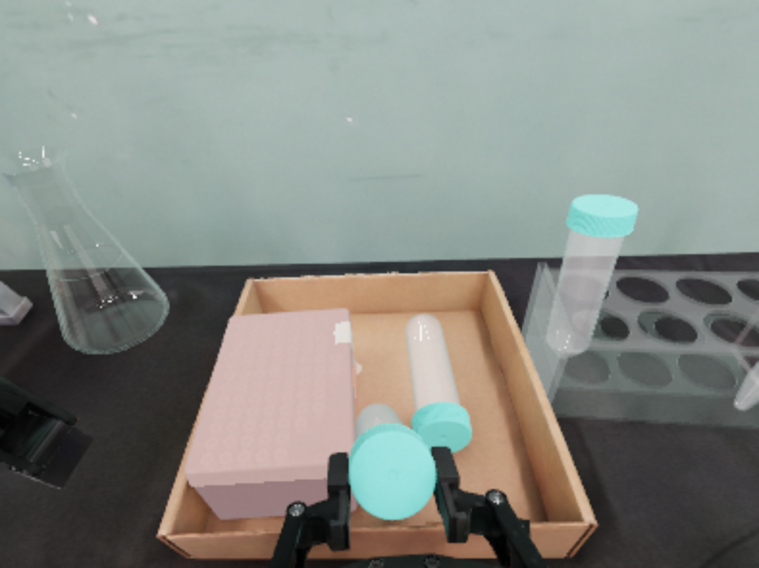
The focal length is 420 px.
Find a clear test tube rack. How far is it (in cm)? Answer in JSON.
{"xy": [696, 387], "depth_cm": 24.4}
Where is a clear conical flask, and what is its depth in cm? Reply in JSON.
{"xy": [110, 305], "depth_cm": 32.5}
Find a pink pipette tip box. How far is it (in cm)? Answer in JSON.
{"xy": [264, 380], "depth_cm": 23.9}
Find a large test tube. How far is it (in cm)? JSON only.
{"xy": [596, 260], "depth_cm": 24.4}
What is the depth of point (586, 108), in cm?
57.6
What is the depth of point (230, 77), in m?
0.572
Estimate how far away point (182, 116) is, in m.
0.608
